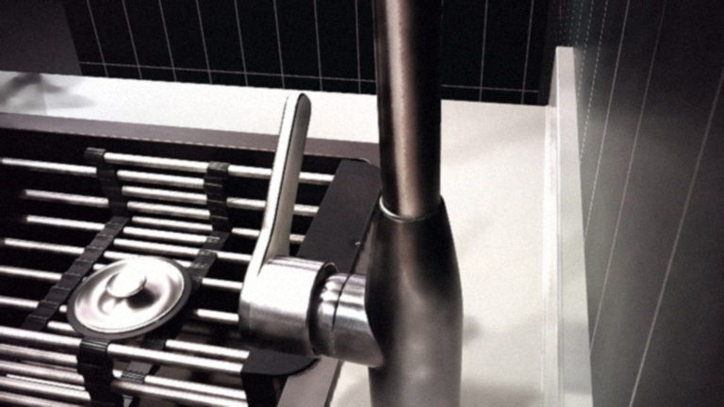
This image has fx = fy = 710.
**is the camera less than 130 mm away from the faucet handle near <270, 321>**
no

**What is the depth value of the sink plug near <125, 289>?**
501 mm

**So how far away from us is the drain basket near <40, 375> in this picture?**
432 mm

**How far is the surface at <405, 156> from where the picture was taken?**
240 mm

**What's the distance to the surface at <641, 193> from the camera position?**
229 mm

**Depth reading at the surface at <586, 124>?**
414 mm

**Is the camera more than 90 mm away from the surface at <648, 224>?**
yes

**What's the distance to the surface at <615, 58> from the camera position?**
322 mm

